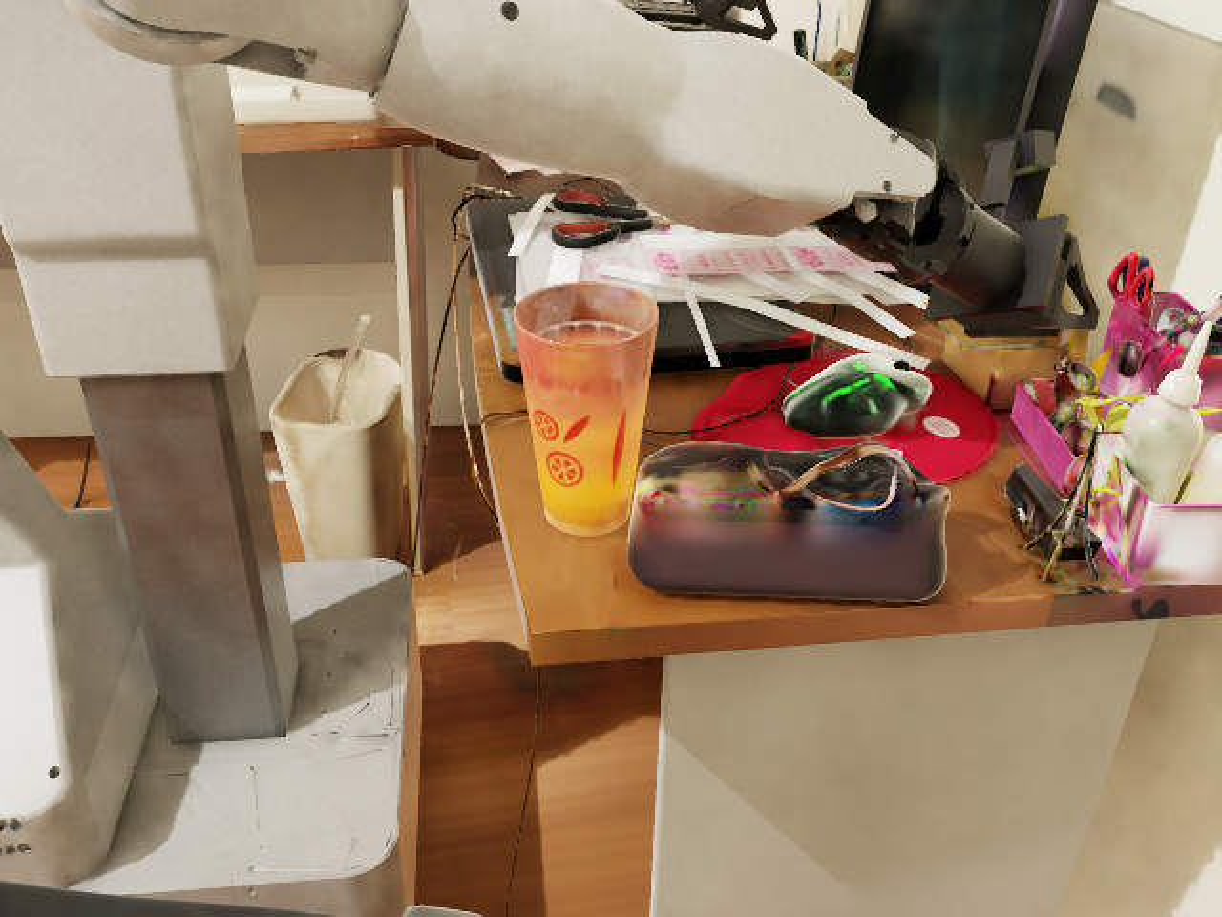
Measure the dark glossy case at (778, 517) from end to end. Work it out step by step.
Real span ≈ 17.8 cm
Edge pixels: (632, 512), (945, 523)
Span in pixels = √((945 - 632)² + (523 - 512)²) = 313 px
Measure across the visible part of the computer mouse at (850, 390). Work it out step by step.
Real span ≈ 6.4 cm
Edge pixels: (832, 363), (880, 435)
Span in pixels = √((880 - 832)² + (435 - 363)²) = 87 px
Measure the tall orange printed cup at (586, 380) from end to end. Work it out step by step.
Real span ≈ 15.9 cm
Edge pixels: (586, 281), (586, 536)
Span in pixels = 536 - 281 = 255 px
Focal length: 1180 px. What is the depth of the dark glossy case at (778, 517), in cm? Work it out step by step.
Depth = focal length · real span / span in pixels = 1180 · 17.8 / 313 = 67.1 cm
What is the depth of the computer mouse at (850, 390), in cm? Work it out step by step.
Depth = focal length · real span / span in pixels = 1180 · 6.4 / 87 = 86.8 cm
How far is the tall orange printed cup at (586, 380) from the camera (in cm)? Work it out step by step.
Depth = focal length · real span / span in pixels = 1180 · 15.9 / 255 = 73.6 cm
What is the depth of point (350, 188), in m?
1.884
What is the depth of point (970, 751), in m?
0.836
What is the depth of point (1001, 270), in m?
0.783
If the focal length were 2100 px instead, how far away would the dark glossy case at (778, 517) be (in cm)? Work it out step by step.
Depth = focal length · real span / span in pixels = 2100 · 17.8 / 313 = 119.4 cm
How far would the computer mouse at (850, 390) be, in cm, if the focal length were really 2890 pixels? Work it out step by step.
Depth = focal length · real span / span in pixels = 2890 · 6.4 / 87 = 212.6 cm
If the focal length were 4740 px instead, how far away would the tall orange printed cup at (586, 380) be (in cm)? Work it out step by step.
Depth = focal length · real span / span in pixels = 4740 · 15.9 / 255 = 295.6 cm
